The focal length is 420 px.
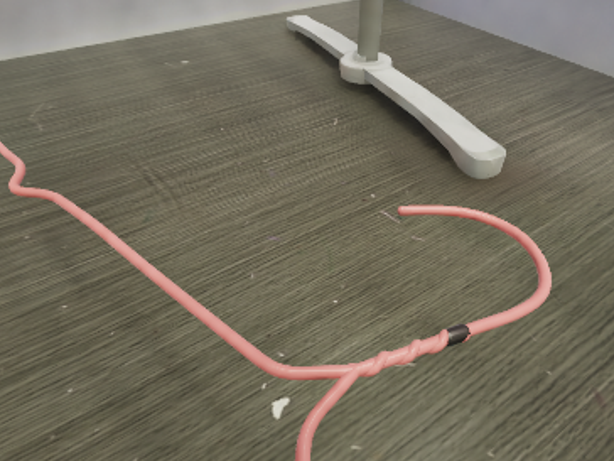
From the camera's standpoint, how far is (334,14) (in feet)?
2.077

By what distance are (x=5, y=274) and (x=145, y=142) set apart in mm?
154

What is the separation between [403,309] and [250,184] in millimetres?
148

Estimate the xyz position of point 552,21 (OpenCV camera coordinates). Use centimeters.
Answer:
(32.2, -27.3, 57.2)

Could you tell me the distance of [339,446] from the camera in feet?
0.577

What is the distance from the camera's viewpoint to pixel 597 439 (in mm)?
181

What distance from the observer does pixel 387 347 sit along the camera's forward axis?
0.214 metres

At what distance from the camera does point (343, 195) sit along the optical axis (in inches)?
12.15

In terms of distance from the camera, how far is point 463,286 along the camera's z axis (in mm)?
246

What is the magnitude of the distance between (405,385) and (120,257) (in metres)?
0.179

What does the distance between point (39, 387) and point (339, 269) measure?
0.163 meters

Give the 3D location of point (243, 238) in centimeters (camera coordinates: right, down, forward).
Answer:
(-4.0, 0.6, 27.1)

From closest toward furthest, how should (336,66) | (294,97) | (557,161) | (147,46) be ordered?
(557,161), (294,97), (336,66), (147,46)

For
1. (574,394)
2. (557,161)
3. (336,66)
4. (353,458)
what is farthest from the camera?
(336,66)

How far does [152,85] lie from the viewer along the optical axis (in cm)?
43.9

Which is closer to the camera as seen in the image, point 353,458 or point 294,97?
point 353,458

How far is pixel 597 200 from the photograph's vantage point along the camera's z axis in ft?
1.023

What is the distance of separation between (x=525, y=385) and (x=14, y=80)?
0.520 m

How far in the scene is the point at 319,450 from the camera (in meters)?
0.175

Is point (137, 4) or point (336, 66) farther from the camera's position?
point (137, 4)

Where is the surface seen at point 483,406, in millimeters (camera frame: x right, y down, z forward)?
(81, 81, 191)

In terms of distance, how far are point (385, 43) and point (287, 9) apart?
219 mm

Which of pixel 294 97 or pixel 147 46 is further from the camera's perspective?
pixel 147 46
